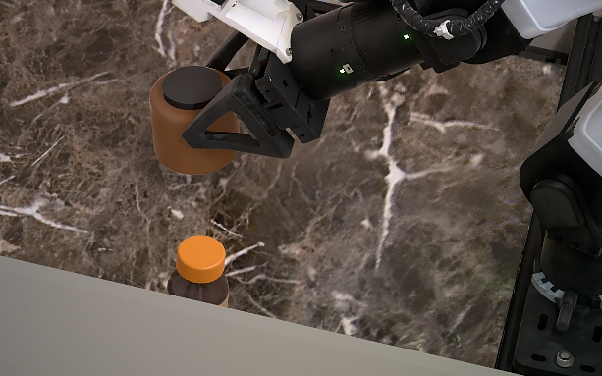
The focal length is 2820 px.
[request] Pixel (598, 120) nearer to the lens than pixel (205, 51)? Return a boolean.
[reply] true
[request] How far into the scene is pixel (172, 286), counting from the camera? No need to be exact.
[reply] roughly 6 feet
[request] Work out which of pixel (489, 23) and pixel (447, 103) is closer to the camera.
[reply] pixel (489, 23)
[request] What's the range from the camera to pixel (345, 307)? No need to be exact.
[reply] roughly 7 feet
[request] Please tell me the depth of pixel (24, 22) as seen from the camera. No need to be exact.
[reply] roughly 7 feet
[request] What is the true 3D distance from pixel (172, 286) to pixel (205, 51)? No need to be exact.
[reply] roughly 1 foot
